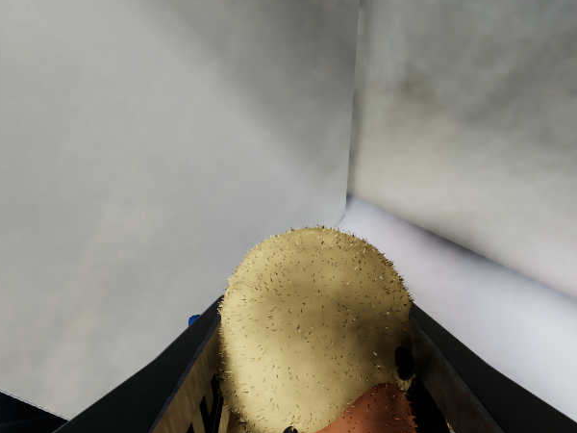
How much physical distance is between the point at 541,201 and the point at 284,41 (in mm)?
153

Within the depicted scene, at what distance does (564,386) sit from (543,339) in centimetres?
2.4

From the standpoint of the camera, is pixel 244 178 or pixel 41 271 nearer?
pixel 41 271

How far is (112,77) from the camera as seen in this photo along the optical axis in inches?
3.32

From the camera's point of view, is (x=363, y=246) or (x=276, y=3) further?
(x=276, y=3)

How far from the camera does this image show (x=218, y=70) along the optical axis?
4.33 inches

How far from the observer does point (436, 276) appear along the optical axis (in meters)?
0.23

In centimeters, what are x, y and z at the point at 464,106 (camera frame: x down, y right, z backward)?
(-5.3, 8.6, -18.1)

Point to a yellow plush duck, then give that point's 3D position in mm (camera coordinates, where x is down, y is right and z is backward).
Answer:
[341,323], at (19, 10, -67)

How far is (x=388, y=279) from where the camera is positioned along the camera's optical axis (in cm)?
8.1

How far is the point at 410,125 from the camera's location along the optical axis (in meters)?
0.21

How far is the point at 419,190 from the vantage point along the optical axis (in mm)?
234

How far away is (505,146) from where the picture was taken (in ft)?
0.60

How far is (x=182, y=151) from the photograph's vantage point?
0.11 m

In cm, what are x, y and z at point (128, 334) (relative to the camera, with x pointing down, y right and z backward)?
(4.1, -5.5, -12.7)

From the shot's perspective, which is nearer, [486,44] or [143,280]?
[143,280]

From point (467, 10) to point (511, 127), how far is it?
0.06 meters
